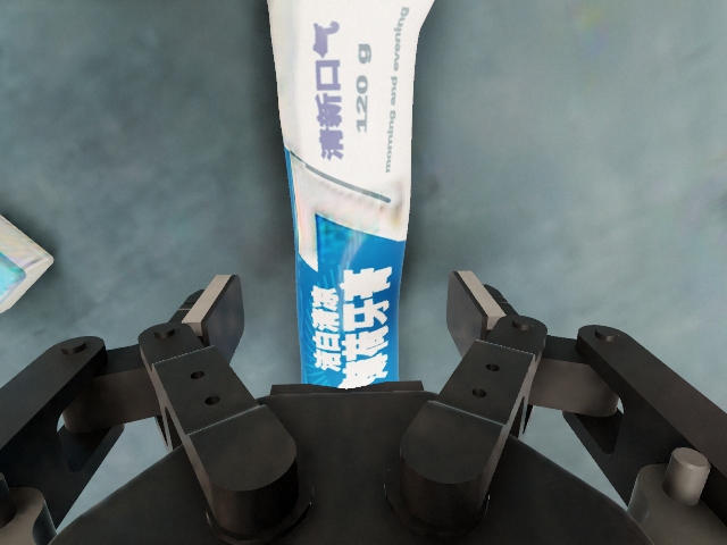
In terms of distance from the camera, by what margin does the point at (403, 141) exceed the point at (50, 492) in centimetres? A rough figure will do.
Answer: About 5 centimeters
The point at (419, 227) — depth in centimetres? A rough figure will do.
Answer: About 17 centimeters
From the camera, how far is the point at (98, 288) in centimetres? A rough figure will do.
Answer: About 17 centimeters
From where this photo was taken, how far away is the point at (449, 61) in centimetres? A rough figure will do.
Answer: About 15 centimeters
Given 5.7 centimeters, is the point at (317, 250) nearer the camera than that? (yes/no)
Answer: No
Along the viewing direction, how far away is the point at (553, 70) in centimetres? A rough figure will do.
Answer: About 15 centimeters
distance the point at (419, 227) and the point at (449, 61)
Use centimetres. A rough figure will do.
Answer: About 6 centimeters
